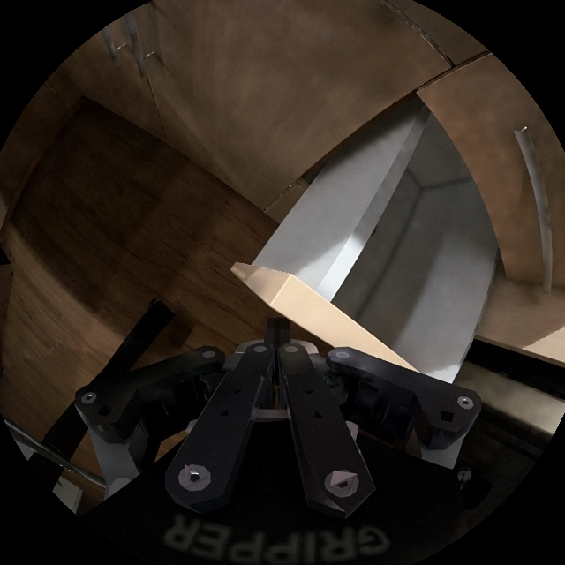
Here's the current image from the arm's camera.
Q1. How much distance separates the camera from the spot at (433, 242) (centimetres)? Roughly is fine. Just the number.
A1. 34

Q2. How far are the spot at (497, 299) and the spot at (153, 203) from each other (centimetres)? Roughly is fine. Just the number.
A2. 95

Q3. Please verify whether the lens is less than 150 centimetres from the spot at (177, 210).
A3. Yes

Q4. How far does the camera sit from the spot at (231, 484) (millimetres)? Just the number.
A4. 25

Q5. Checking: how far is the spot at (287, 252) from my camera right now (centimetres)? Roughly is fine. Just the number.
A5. 22

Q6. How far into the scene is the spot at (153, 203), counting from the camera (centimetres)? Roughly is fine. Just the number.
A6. 64

